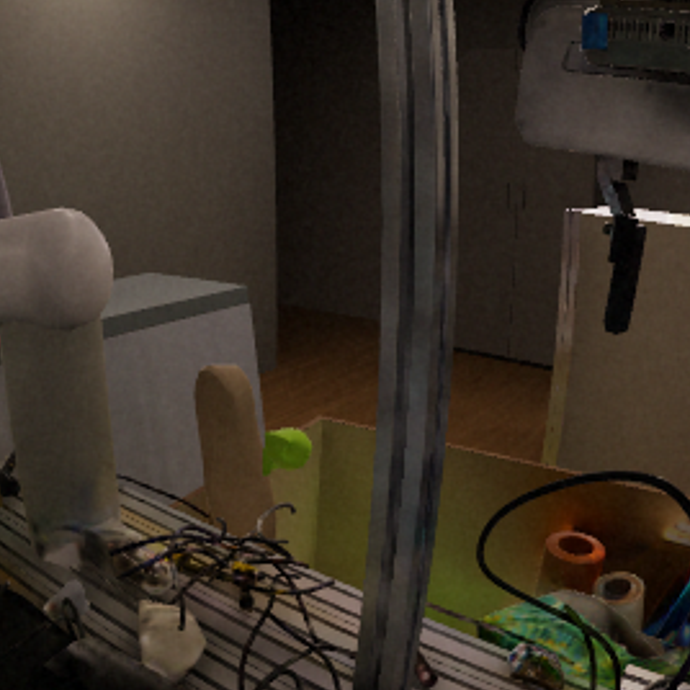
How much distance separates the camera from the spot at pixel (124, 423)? 2127 millimeters.
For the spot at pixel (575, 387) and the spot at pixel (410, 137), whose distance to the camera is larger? The spot at pixel (575, 387).
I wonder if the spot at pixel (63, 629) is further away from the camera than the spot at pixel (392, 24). Yes.
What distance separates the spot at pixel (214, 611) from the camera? 742 millimeters.
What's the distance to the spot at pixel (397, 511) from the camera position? 402 millimeters.
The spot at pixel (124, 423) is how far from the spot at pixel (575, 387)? 1335 millimeters.
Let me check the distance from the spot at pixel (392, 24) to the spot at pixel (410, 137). 56 millimeters.
